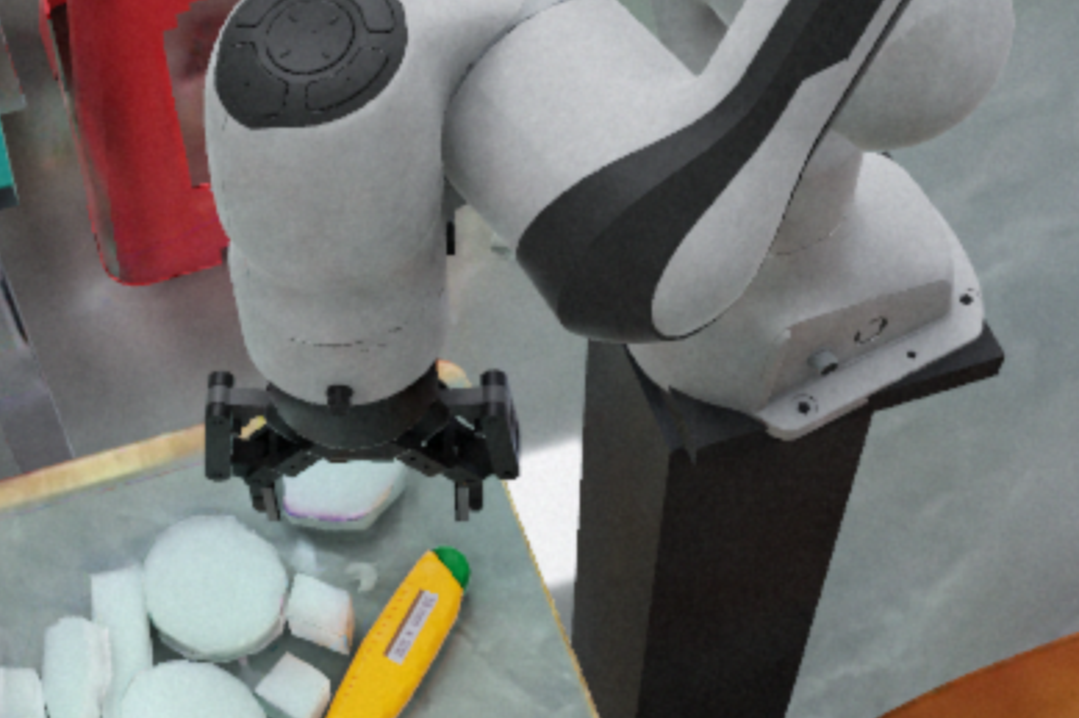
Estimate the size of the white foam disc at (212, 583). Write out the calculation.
Actual size ≈ 8.8 cm
Opposite edges: (181, 521), (247, 653)
Apparent size = √((247 - 181)² + (653 - 521)²) = 148 px
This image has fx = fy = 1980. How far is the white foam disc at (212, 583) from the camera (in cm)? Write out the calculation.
Distance from the camera = focal length × actual size / apparent size = 1980 × 8.8 / 148 = 117.7 cm
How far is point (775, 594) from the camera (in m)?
1.450
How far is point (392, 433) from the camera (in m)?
0.859
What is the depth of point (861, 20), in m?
0.695
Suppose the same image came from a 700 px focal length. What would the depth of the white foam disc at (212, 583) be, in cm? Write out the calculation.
Distance from the camera = focal length × actual size / apparent size = 700 × 8.8 / 148 = 41.6 cm
